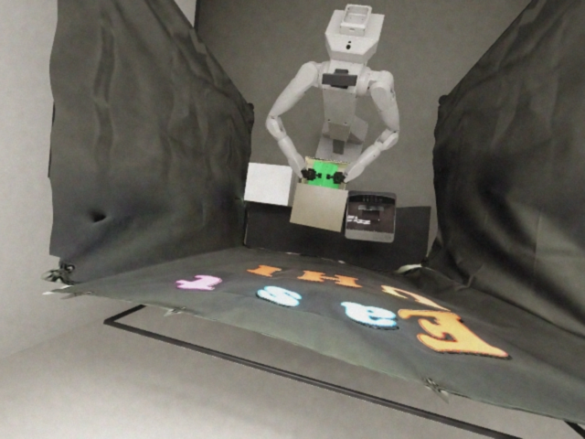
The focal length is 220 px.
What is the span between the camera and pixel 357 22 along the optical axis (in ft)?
3.59

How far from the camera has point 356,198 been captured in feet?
6.75

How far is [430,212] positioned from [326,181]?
4.875 feet

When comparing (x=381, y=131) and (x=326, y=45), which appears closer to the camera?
(x=326, y=45)

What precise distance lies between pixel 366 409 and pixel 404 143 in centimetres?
260.9

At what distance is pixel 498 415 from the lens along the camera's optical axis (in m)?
1.40

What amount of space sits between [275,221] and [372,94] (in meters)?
1.92

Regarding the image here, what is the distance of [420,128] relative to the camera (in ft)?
8.43

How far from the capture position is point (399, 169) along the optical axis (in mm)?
2608

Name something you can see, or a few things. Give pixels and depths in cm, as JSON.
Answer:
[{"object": "dark washing machine lid", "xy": [371, 212], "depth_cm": 202.2}]

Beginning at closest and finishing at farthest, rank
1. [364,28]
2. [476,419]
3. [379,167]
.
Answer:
[364,28] < [476,419] < [379,167]

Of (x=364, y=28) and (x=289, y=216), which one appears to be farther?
(x=289, y=216)

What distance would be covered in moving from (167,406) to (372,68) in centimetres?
372.2

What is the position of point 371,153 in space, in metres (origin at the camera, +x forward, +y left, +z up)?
(1.588, -0.582, 0.488)

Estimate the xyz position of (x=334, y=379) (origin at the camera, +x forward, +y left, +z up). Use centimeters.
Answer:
(160.1, -30.9, -118.3)

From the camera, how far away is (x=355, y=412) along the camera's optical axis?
1.33 m

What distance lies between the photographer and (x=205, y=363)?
5.396 ft

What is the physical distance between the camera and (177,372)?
5.015 ft
